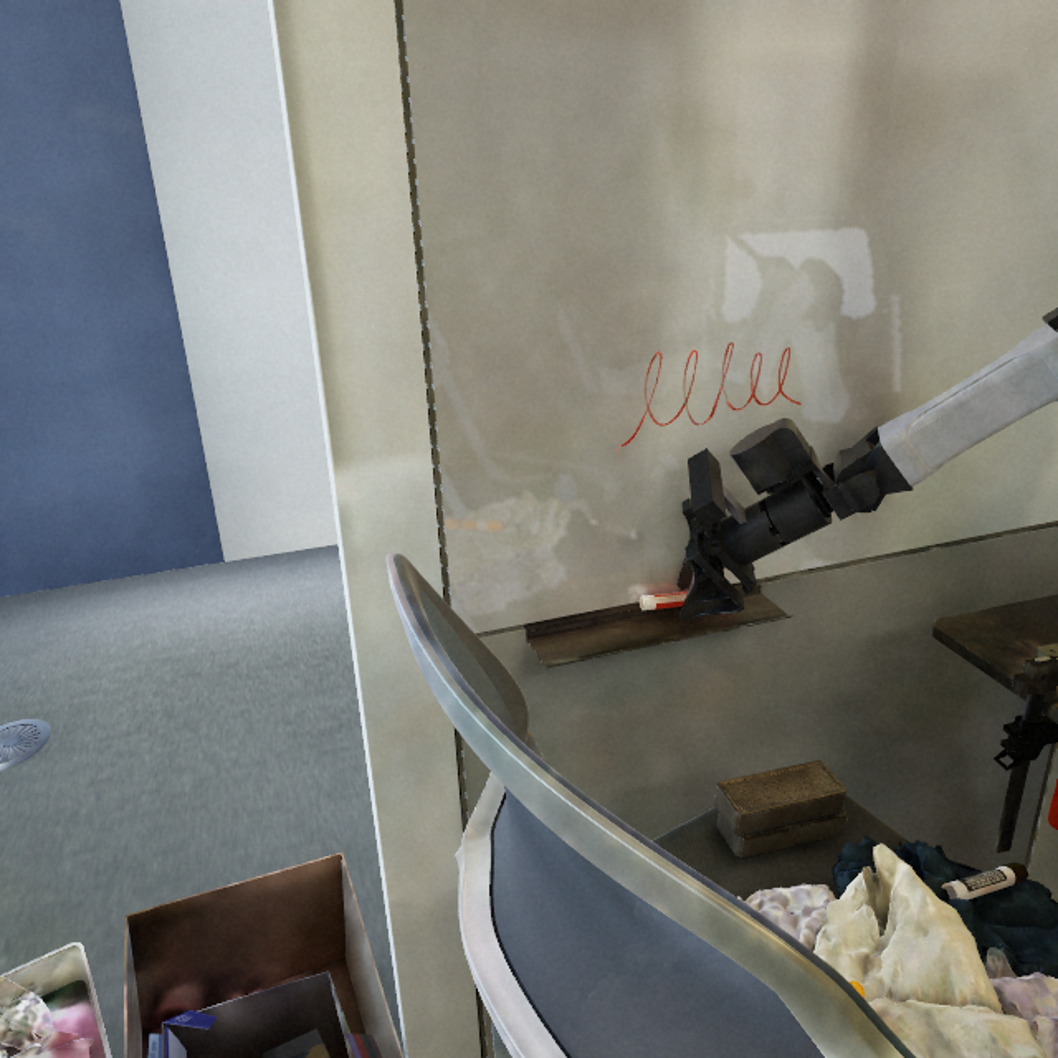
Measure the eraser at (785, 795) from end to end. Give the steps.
Actual size ≈ 13.2 cm
Endpoints: (717, 811), (842, 783)
Size in the image = √((842 − 717)² + (811 − 783)²) = 128 px
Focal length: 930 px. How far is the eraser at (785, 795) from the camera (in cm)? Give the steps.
Depth = focal length × actual size ÷ size in the image = 930 × 13.2 ÷ 128 = 95.9 cm
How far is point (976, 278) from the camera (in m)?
1.09
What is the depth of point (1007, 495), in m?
1.23
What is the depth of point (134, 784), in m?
2.27
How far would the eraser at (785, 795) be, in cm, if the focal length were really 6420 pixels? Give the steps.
Depth = focal length × actual size ÷ size in the image = 6420 × 13.2 ÷ 128 = 662.1 cm
